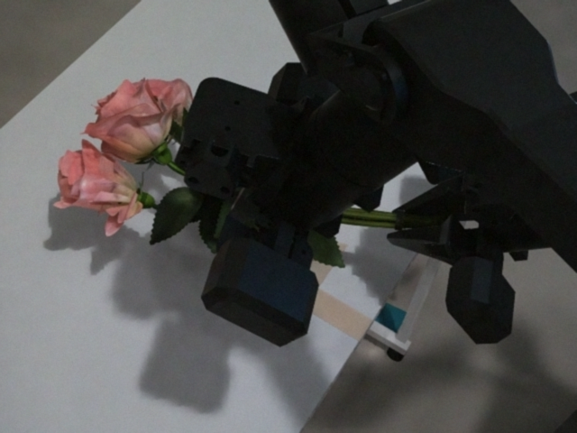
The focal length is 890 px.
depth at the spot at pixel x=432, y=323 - 161.1cm
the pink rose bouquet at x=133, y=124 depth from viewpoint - 67.6cm
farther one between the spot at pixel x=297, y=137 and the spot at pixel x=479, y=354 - the spot at pixel x=479, y=354
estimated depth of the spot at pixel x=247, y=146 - 49.6cm
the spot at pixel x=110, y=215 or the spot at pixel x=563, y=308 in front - the spot at pixel x=110, y=215
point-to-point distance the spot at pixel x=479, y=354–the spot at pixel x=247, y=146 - 118.3cm
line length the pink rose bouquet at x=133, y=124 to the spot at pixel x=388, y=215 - 20.9cm
